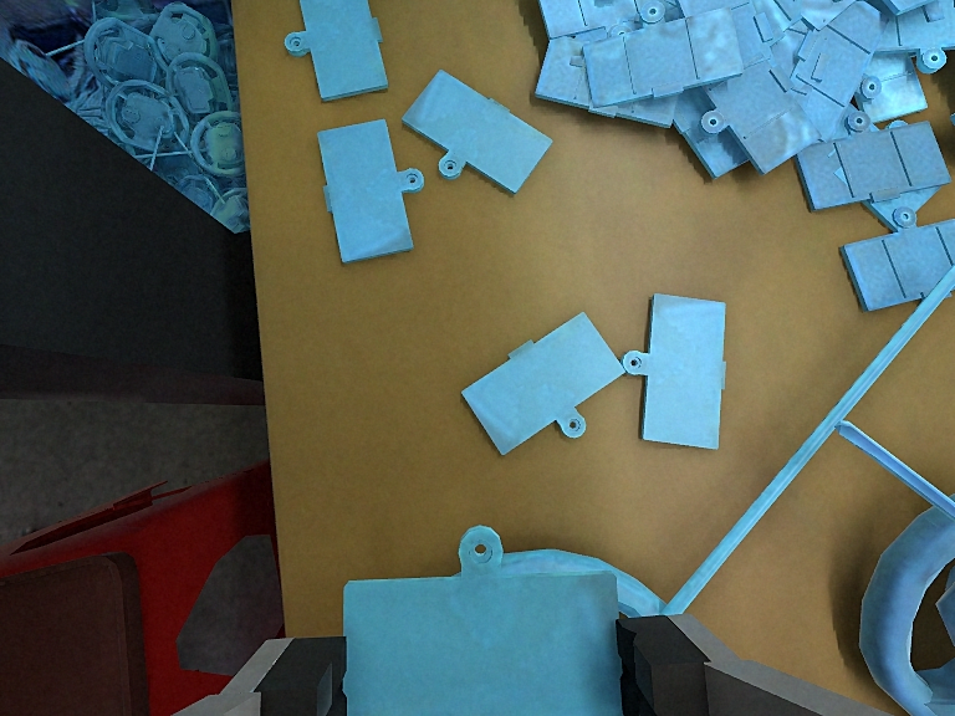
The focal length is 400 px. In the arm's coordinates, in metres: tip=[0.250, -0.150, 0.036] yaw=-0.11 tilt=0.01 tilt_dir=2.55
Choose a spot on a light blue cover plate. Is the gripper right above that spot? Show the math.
Light blue cover plate: at (338, 22)
Where the gripper would land: (478, 572)
Gap right in the image ≈ -0.045 m
Gap up in the image ≈ 0.202 m
Image right, in the arm's axes = (cos(yaw), sin(yaw)) = (cos(-0.11), sin(-0.11)) = (0.994, -0.110)
Image up, in the arm's axes = (-sin(yaw), cos(yaw)) = (0.110, 0.994)
Move = gap right × image right + gap up × image up = -0.045 × (0.994, -0.110) + 0.202 × (0.110, 0.994) = (-0.023, 0.206) m
Target = tip + move = (0.250, -0.150) + (-0.023, 0.206) = (0.227, 0.056) m
Distance to move = √((-0.023)² + 0.206²) = 0.207 m
Lined up (within 0.02 m)? 0.207 ≥ 0.02, so no
